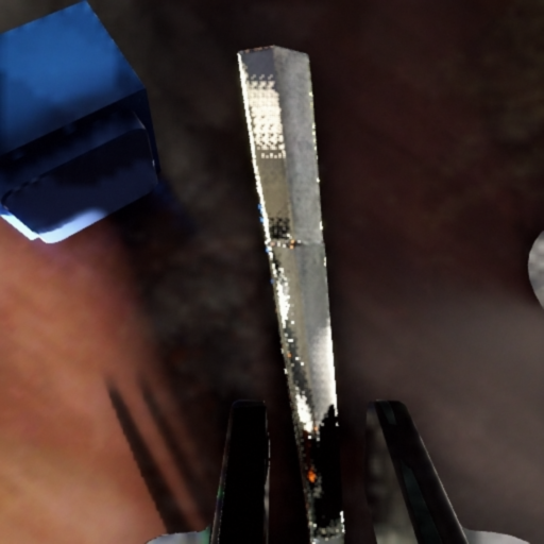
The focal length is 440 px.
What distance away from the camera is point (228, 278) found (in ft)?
0.33

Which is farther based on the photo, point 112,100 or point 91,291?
point 91,291

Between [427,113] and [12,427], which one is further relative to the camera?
[427,113]

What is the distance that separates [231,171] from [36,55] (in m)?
0.05

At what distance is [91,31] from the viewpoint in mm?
74

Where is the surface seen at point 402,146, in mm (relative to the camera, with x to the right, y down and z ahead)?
(34, -33, 117)

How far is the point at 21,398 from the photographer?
8.9cm

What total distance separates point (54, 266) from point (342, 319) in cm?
6.6

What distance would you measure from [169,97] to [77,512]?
0.09 metres

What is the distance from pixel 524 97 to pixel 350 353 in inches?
3.60

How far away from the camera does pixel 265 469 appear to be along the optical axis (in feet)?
0.22

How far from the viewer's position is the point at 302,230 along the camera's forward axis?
0.331ft

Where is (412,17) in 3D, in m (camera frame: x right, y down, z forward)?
(0.041, -0.073, 0.127)

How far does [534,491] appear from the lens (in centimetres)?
10.2

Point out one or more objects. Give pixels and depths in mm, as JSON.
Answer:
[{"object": "silver utensil", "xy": [291, 109], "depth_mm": 109}]

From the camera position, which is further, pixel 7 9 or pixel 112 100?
pixel 7 9

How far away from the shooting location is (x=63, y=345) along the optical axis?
9.3cm

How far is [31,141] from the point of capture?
6.8 centimetres
